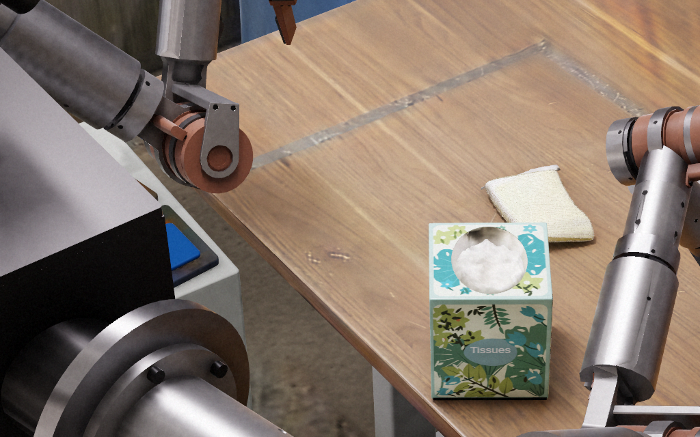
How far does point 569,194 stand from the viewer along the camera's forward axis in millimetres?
2177

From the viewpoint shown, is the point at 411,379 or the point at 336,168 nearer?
the point at 411,379

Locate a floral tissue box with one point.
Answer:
[501,349]

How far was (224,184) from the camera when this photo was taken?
1.821m

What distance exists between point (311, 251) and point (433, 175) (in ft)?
0.594

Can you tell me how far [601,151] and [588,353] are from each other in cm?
71.5

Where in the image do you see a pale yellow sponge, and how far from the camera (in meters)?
(552,207), 2.120 meters

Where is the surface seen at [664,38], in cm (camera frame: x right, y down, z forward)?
(37.3, -21.4, 240.6)

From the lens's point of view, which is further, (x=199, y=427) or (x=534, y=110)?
(x=534, y=110)

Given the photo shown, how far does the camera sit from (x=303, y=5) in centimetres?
359.6

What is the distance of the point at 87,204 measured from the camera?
1.330m

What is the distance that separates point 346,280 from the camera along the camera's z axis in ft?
6.823

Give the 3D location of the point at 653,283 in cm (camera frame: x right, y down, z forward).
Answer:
(23.5, 5.0, 156.4)

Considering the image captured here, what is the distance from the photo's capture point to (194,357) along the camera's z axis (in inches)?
50.56

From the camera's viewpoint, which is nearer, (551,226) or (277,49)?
(551,226)

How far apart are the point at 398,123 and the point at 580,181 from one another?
8.97 inches

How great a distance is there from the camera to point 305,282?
6.825 feet

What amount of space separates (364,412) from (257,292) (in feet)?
1.143

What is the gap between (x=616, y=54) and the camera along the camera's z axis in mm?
2384
